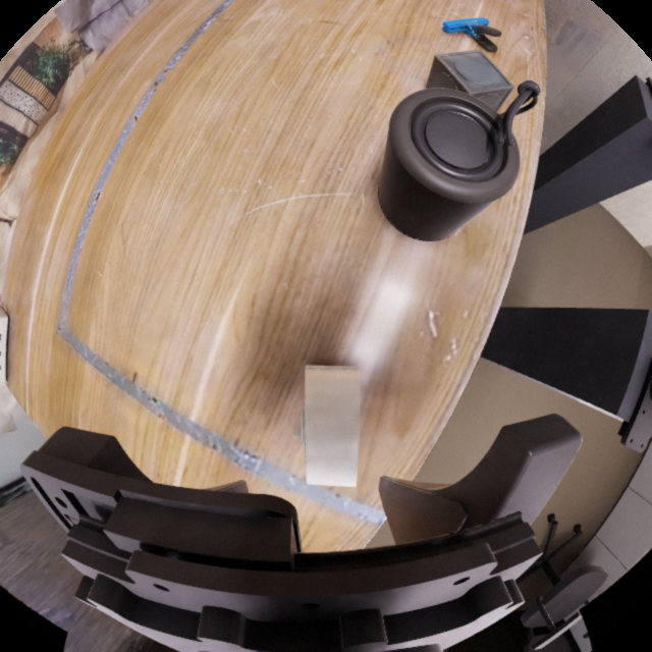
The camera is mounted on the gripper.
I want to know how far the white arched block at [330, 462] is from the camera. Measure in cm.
Looks like 15.6 centimeters.
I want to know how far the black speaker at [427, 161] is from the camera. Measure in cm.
Looks like 12.8 centimeters.
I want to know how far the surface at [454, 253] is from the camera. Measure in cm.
Looks like 22.3 centimeters.
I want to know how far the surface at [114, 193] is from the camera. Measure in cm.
Looks like 25.5 centimeters.
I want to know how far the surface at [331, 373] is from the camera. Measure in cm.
Looks like 20.3 centimeters.
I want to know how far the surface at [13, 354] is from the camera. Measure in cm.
Looks like 30.1 centimeters.
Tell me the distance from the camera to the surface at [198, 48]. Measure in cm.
I'd say 23.3 centimeters.
